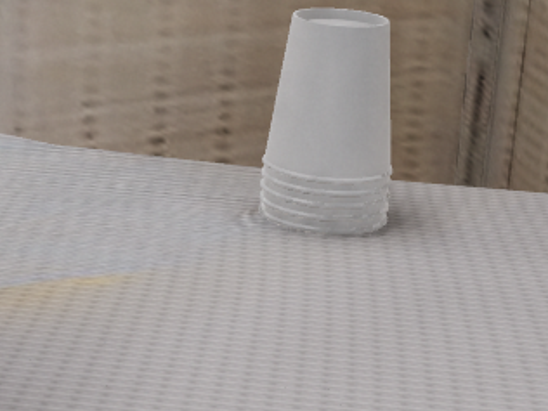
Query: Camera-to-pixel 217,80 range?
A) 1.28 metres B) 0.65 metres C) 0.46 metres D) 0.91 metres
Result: A
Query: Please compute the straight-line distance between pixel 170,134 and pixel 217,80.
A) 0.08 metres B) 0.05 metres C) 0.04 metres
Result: B
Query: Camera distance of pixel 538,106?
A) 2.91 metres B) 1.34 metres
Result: B
